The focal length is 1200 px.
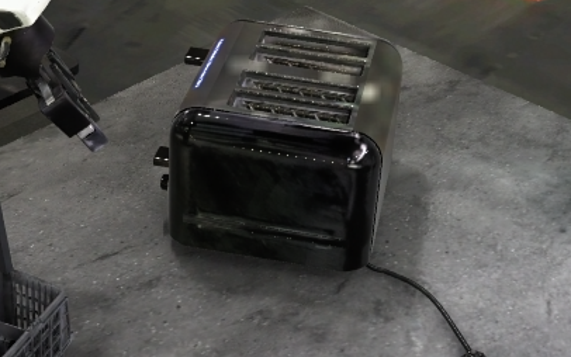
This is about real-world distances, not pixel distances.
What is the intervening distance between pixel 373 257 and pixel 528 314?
0.639 feet

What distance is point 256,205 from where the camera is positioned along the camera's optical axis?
1.36 metres

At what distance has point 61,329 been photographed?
118.3 cm

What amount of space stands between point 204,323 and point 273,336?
77mm

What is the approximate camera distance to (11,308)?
1219 mm

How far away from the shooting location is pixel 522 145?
1.67 metres

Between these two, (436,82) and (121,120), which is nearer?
(121,120)

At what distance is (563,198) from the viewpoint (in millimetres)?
1570

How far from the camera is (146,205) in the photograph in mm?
1504

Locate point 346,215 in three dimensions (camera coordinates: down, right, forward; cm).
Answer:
(4.2, 6.9, 134.6)

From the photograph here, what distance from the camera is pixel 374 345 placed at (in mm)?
1315

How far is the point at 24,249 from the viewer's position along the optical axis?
1.42 m

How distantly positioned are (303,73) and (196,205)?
0.20 metres

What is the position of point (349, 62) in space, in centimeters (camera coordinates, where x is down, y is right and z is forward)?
(-14.2, 7.8, 146.0)

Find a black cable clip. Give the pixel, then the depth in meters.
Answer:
(473, 353), 1.295 meters

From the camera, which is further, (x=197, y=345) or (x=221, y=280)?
(x=221, y=280)

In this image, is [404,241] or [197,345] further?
[404,241]

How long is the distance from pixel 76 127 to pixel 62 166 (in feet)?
1.19
